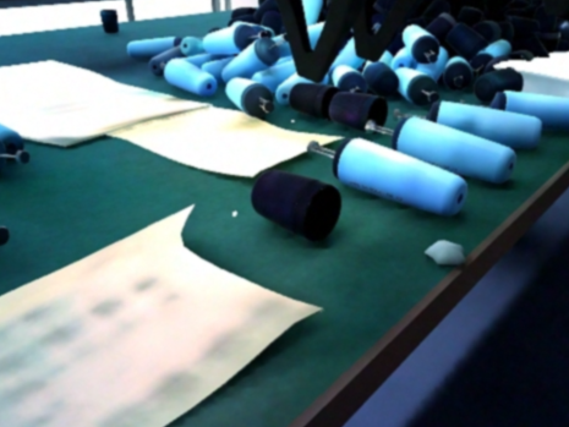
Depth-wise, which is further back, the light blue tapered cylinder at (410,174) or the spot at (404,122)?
spot at (404,122)
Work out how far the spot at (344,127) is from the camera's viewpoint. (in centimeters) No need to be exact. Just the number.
51
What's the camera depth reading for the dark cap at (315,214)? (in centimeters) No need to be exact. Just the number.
33
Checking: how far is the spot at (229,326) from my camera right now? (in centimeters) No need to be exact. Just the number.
24
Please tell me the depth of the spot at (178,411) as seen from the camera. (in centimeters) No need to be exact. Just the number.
20
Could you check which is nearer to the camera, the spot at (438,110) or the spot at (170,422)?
spot at (170,422)
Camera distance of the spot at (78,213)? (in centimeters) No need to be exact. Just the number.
36
